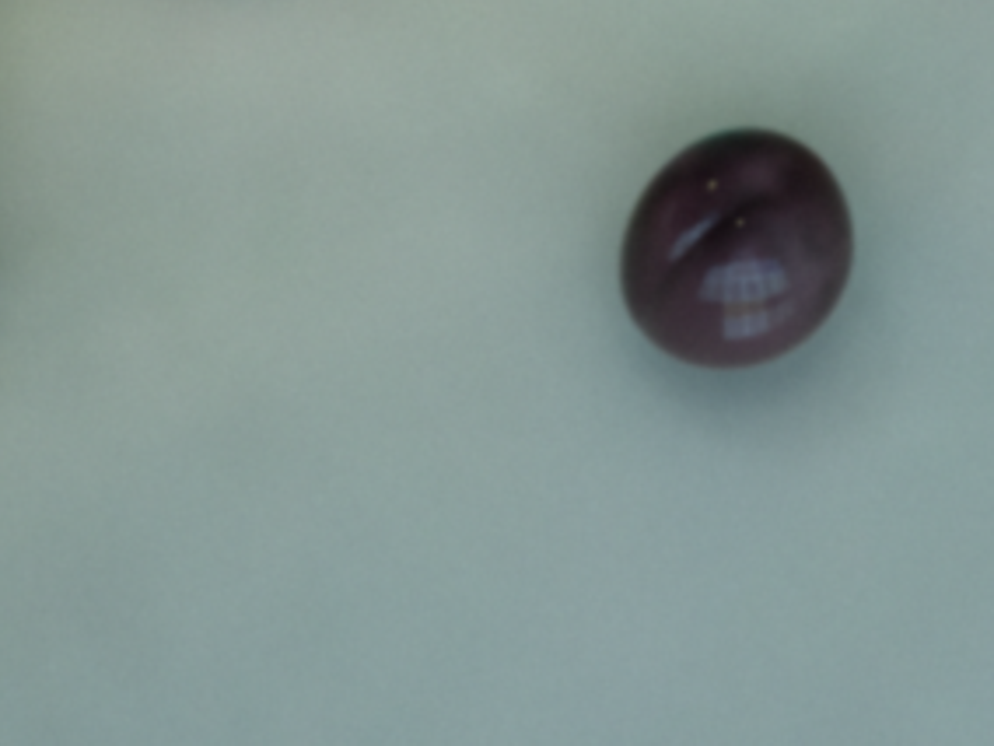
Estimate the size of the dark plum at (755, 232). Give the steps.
Real span ~ 5.9 cm
Edges: (647, 341), (825, 162)
Apparent span = sqrt((825 - 647)**2 + (341 - 162)**2) = 252 px
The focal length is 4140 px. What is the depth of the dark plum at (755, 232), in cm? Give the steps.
Depth = focal length * real span / apparent span = 4140 * 5.9 / 252 = 96.9 cm
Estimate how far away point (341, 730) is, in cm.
92.7
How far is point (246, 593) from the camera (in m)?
0.950
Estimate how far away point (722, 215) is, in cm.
95.6
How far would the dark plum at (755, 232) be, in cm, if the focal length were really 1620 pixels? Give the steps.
Depth = focal length * real span / apparent span = 1620 * 5.9 / 252 = 37.9 cm
